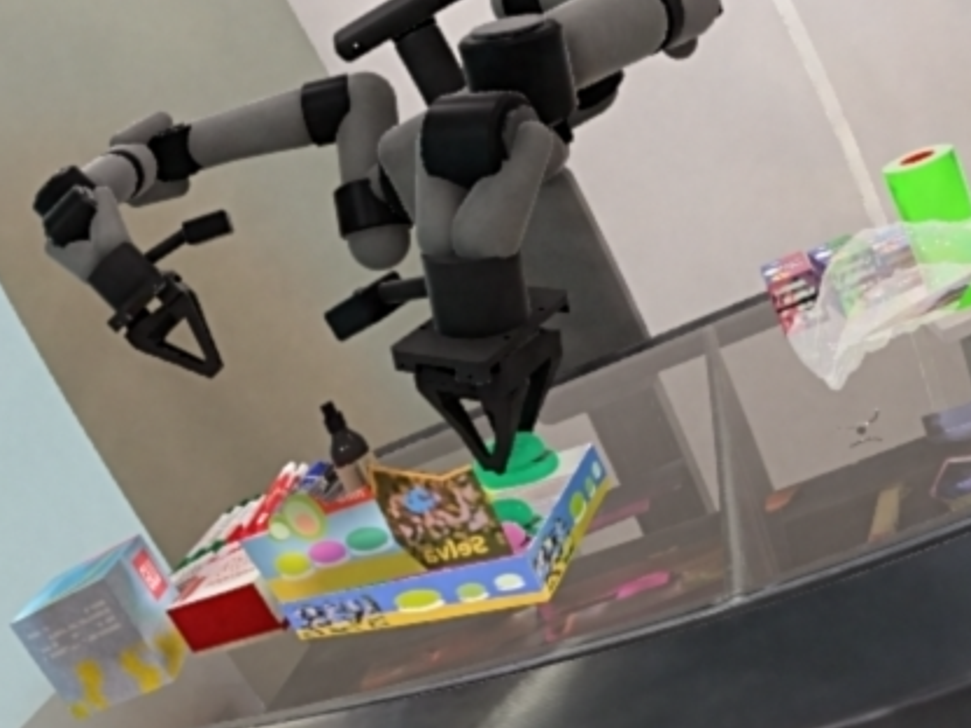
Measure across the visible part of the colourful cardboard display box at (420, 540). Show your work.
Physical span ≈ 21.7 cm
Opposite edges: (254, 565), (592, 515)
Apparent span = √((592 − 254)² + (565 − 515)²) = 342 px
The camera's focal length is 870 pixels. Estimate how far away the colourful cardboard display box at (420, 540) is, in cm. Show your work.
Depth = focal length × physical span / apparent span = 870 × 21.7 / 342 = 55.2 cm
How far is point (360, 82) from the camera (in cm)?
101.9
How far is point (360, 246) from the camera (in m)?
1.044
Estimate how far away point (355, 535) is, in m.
0.503
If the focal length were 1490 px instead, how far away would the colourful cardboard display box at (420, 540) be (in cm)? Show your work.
Depth = focal length × physical span / apparent span = 1490 × 21.7 / 342 = 94.5 cm
